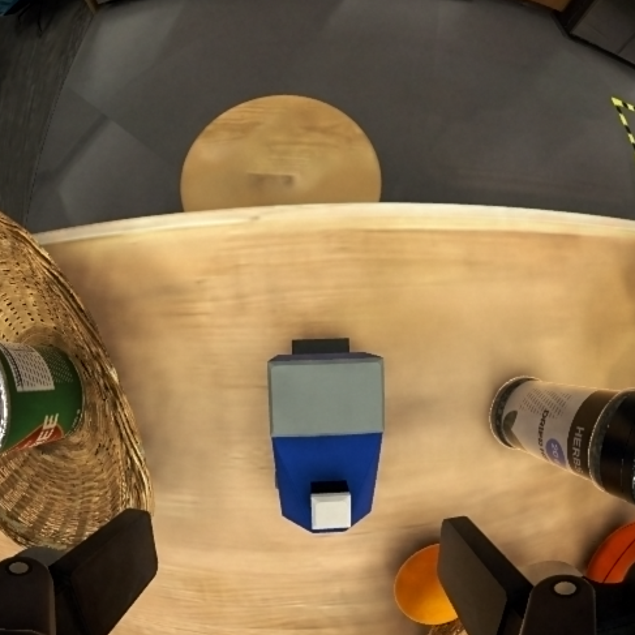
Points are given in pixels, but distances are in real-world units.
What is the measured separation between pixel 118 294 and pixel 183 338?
0.056 m

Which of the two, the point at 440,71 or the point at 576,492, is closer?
the point at 576,492

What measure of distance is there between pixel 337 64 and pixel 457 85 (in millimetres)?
575

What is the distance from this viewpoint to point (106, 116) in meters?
1.246

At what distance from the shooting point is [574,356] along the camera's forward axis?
21.3cm

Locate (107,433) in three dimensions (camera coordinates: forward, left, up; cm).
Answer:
(19.7, 13.8, -7.8)

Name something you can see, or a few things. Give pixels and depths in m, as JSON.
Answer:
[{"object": "brown basket", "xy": [77, 445], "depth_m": 0.195}, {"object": "tin can", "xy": [3, 378], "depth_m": 0.123}, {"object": "blue toy vehicle", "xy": [322, 441], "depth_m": 0.146}]

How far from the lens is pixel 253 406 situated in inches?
8.08

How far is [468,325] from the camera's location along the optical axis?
0.697ft

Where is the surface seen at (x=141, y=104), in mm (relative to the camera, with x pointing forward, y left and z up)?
(1255, 800, 950)

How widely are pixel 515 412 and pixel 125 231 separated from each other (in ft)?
0.894

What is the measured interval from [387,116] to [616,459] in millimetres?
1501

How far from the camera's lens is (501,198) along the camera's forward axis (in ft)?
4.209

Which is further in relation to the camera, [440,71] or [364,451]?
[440,71]

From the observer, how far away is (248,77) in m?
1.281

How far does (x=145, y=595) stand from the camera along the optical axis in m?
0.191

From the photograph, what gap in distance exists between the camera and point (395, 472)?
204 millimetres

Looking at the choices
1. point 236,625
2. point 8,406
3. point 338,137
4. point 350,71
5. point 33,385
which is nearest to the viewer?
point 8,406
